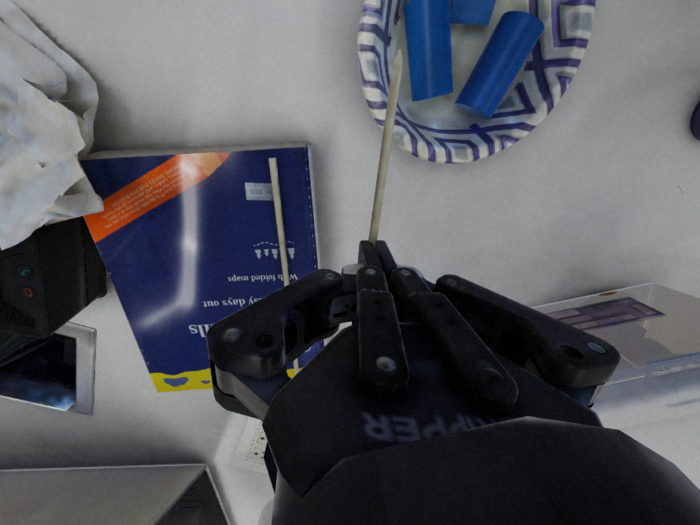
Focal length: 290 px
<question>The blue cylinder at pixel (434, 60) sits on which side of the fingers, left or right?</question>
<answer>Right.</answer>
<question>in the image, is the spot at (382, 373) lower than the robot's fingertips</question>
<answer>Yes.</answer>
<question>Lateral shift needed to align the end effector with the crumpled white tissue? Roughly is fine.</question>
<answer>Close to 9 inches left.</answer>
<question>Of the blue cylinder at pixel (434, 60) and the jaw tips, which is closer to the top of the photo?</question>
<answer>The blue cylinder at pixel (434, 60) is closer to the top edge than the jaw tips.</answer>
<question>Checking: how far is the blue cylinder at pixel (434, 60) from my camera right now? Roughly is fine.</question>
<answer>8 inches from the camera.</answer>
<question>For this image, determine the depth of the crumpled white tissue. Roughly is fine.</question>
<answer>The depth is 8 inches.</answer>
